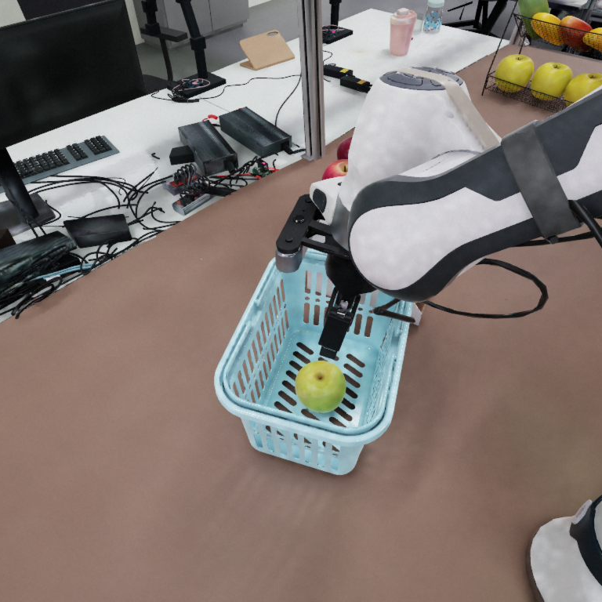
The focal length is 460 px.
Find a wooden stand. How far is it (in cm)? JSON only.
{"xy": [273, 50], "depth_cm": 183.4}
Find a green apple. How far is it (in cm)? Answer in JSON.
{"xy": [323, 388], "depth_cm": 71.2}
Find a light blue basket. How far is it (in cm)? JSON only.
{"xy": [387, 357], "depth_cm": 63.7}
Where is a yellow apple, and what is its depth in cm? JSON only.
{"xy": [511, 67], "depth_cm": 145.2}
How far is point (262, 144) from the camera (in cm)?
133.5
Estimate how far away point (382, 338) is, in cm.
80.3
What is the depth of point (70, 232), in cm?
109.4
